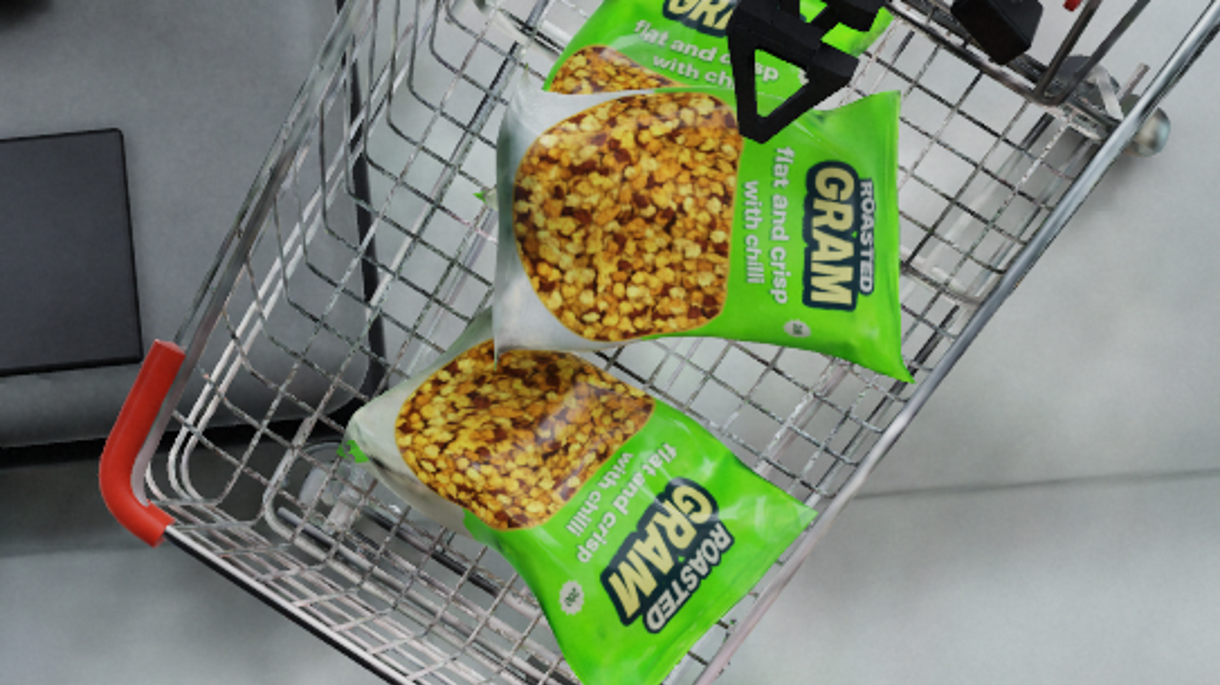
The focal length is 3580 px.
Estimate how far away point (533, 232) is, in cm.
189.7
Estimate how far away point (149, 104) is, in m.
2.256
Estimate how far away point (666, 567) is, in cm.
192.6
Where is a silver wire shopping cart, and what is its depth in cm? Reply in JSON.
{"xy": [335, 488], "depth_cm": 233.0}
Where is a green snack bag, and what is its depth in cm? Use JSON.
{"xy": [726, 227], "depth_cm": 190.3}
